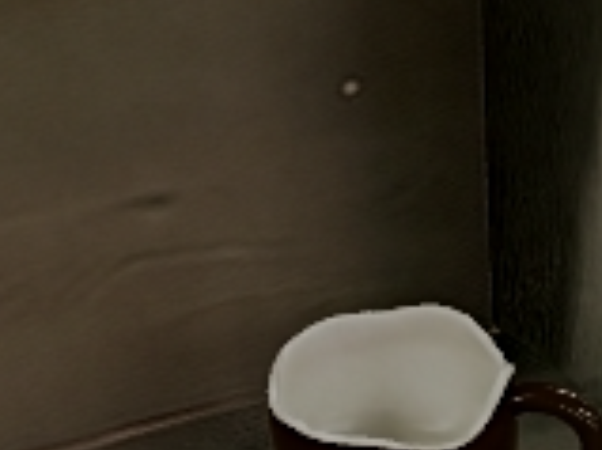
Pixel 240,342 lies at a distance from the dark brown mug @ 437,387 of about 112 millimetres.
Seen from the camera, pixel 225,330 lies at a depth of 980 millimetres.
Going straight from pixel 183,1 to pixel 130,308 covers 141 millimetres.
